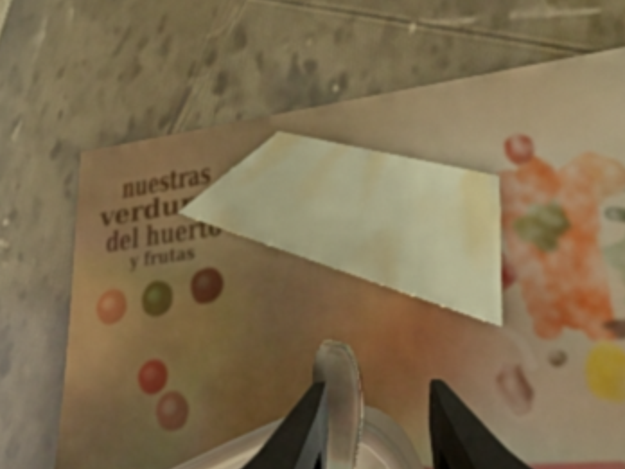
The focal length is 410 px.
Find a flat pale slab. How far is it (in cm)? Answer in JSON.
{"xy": [417, 221], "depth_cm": 16.9}
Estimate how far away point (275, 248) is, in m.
0.182
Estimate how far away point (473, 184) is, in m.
0.167
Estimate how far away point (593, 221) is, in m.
0.157
